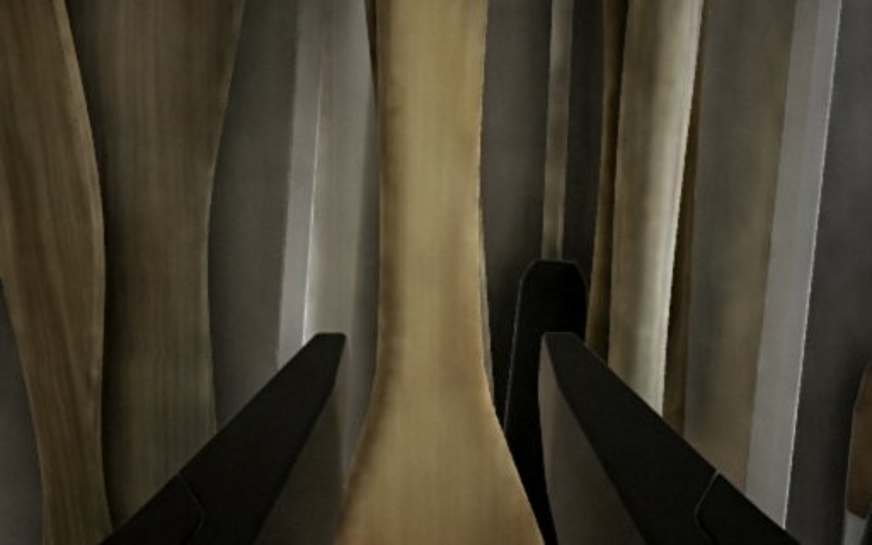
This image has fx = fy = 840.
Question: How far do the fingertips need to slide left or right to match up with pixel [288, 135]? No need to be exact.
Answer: left: 3 centimetres

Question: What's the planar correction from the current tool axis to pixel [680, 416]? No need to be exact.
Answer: right: 5 centimetres, then down: 4 centimetres

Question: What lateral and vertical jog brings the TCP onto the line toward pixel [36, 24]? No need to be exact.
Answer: left: 7 centimetres, then up: 3 centimetres

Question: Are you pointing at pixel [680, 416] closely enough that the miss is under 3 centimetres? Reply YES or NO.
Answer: NO

